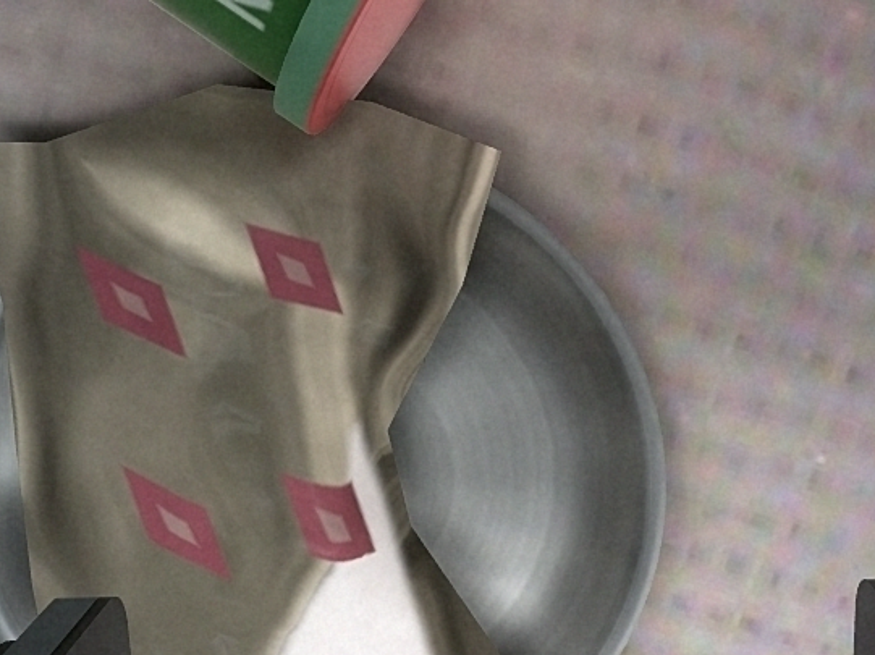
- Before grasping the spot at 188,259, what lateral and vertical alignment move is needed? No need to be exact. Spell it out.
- Five centimetres left, four centimetres up
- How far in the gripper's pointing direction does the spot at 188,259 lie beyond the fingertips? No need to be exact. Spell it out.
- Seven centimetres
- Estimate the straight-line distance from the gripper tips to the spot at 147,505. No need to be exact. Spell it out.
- Nine centimetres
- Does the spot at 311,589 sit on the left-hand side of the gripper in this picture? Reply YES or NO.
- YES
